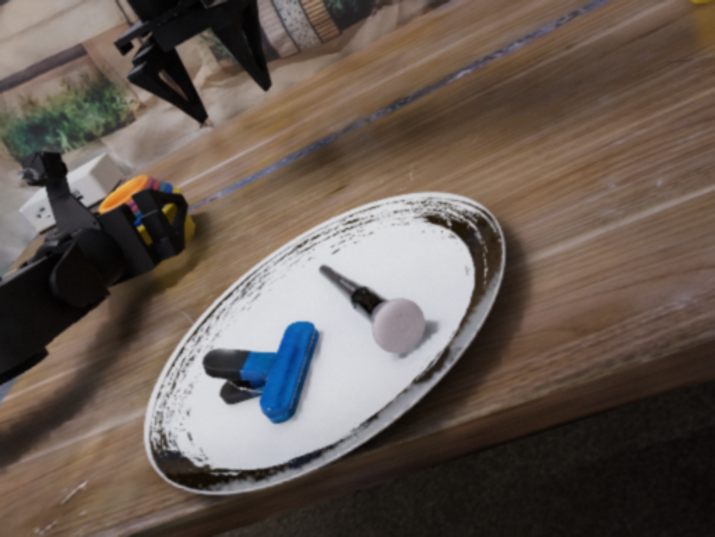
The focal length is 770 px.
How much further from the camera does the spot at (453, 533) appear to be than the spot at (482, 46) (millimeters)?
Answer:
That's about 664 millimetres.
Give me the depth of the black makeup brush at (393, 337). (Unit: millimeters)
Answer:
434 millimetres, roughly.
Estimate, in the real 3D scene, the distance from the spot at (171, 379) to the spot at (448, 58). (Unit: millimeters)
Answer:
Somewhere around 470 millimetres.
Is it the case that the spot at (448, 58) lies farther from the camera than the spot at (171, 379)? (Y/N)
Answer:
Y.
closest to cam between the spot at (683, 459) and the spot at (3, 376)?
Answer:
the spot at (3, 376)
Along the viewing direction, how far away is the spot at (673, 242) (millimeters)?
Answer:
The depth is 405 millimetres.
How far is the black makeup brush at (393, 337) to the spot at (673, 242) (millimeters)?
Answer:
My estimate is 158 millimetres.
